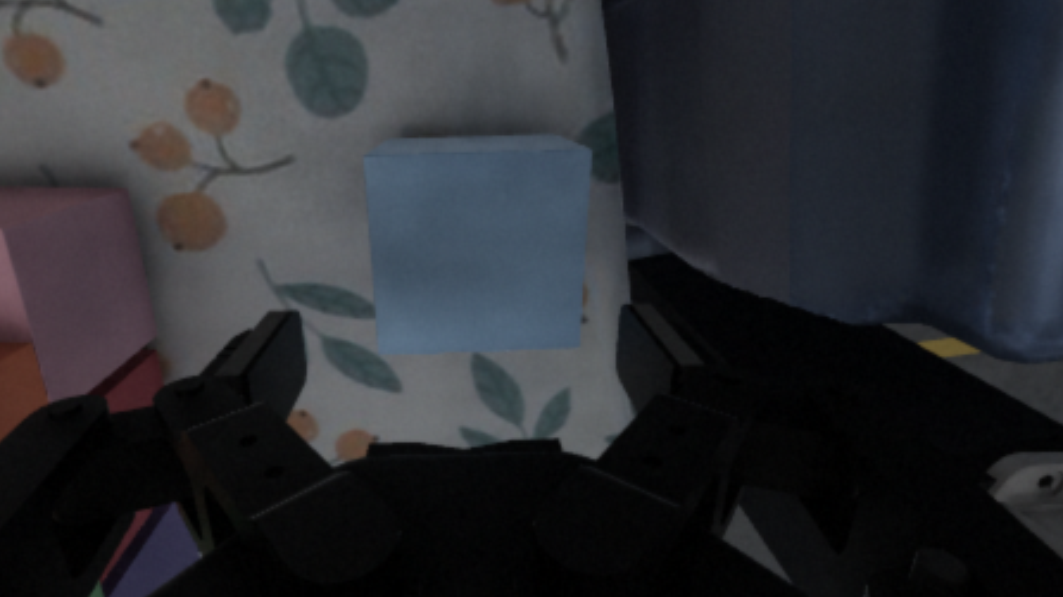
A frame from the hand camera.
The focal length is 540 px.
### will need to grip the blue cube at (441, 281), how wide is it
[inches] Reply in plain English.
A grasp on the blue cube at (441, 281) requires a jaw opening of about 3 in.

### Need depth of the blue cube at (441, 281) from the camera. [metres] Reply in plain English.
The z-distance from the camera to the blue cube at (441, 281) is 0.18 m.

